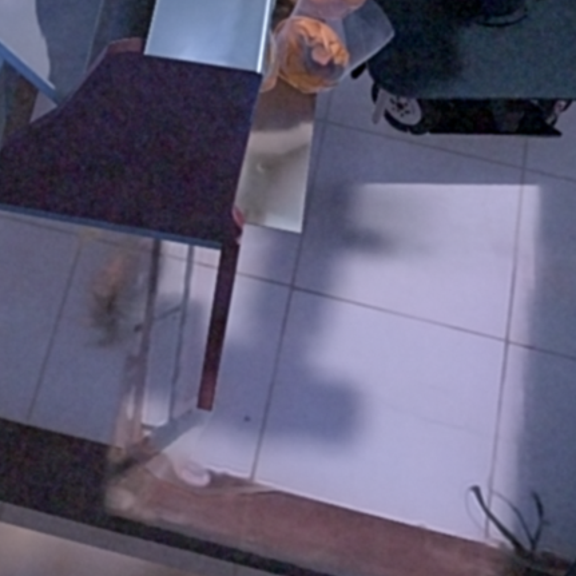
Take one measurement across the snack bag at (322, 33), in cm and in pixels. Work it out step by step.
Real size ~ 13.4 cm
Edge pixels: (295, 6), (356, 66)
Size in pixels = sqrt((356 - 295)**2 + (66 - 6)**2) = 86 px
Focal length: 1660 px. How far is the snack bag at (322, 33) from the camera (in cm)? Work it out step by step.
Distance = focal length * real size / size in pixels = 1660 * 13.4 / 86 = 258.7 cm
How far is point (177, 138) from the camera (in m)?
2.29
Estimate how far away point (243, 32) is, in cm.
216.0
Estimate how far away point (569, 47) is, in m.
3.19
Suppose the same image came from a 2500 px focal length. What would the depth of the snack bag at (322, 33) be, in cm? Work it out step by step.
Distance = focal length * real size / size in pixels = 2500 * 13.4 / 86 = 389.5 cm
